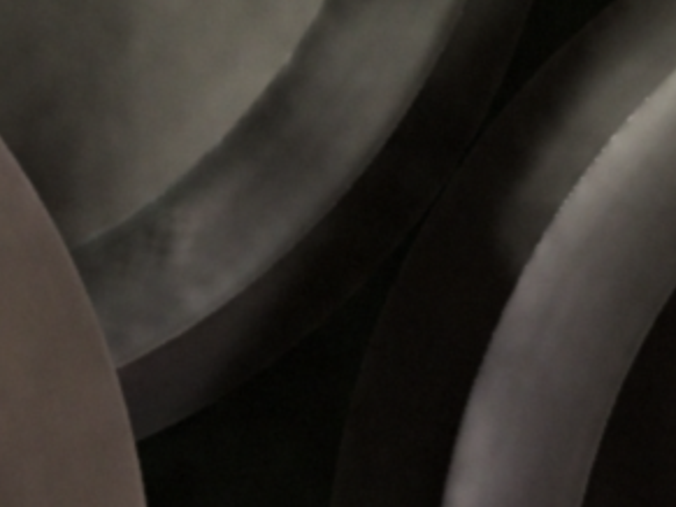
Give the depth of the spot at 314,84 relative to the camera. [cm] Roughly is fine.

54 centimetres

Give the depth of the spot at 242,29 relative to the camera. [cm] Roughly is fine.

63 centimetres

Give the depth of the spot at 674,452 relative to the camera. [cm] Roughly is fine.

60 centimetres

Give the depth of the spot at 191,19 relative to the camera. [cm] Roughly is fine.

63 centimetres

Give the depth of the spot at 514,466 relative to the camera. [cm] Roughly is fine.

50 centimetres

